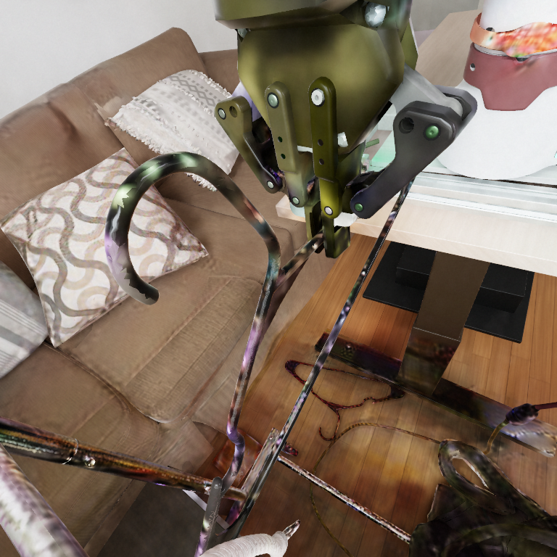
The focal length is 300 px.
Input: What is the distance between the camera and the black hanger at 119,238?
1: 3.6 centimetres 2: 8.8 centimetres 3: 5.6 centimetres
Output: 2
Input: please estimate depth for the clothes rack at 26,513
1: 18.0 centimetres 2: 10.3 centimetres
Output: 1
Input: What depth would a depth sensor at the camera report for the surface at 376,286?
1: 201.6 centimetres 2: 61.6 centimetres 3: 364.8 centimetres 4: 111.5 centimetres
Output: 4
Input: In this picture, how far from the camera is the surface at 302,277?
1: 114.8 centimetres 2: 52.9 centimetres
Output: 1
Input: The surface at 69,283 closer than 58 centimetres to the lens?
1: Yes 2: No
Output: 2
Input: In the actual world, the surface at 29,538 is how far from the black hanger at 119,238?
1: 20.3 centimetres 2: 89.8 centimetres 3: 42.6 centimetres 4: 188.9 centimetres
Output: 1
